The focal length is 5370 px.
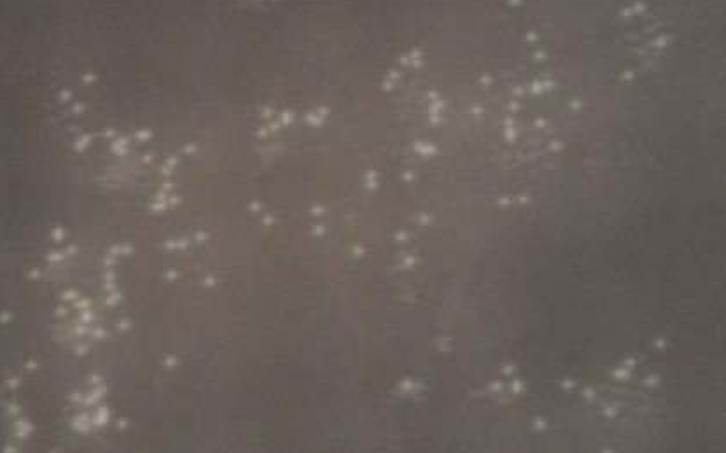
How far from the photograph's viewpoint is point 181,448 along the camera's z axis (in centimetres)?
68.1

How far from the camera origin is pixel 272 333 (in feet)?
2.267

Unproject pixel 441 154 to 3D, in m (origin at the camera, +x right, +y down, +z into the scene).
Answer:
(0.010, -0.009, 0.706)

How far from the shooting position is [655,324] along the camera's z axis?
68.7 centimetres

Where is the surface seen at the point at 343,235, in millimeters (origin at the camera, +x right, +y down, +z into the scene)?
(-3, 1, 699)

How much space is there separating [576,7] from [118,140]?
0.064 meters

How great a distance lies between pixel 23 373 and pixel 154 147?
39mm

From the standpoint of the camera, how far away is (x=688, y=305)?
0.688 metres

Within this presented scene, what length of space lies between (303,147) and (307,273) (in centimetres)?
2.1

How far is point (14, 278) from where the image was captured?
0.700 m

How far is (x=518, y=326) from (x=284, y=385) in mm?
31

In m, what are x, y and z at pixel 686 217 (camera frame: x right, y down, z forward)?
(0.042, -0.001, 0.696)

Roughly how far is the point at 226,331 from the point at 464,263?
0.105 feet

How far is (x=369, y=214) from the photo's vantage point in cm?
70.1

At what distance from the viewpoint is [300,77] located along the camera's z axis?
2.347 feet

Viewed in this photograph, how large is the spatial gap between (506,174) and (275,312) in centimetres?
3.6

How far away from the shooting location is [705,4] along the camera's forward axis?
0.717 m

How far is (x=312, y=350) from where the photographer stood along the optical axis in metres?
0.689
